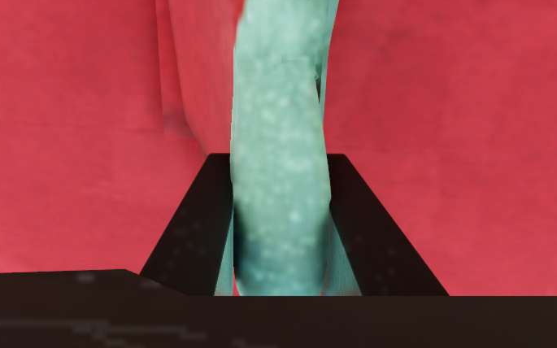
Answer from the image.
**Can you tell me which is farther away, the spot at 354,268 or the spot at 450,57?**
The spot at 450,57

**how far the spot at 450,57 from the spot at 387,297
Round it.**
0.16 m

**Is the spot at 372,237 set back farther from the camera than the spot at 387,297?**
Yes

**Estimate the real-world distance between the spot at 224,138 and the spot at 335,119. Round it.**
0.04 m

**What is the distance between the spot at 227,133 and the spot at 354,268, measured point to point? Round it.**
0.05 m

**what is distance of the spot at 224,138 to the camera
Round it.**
0.17 m

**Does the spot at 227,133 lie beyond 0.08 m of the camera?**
Yes

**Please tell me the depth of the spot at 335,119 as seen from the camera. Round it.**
0.20 m

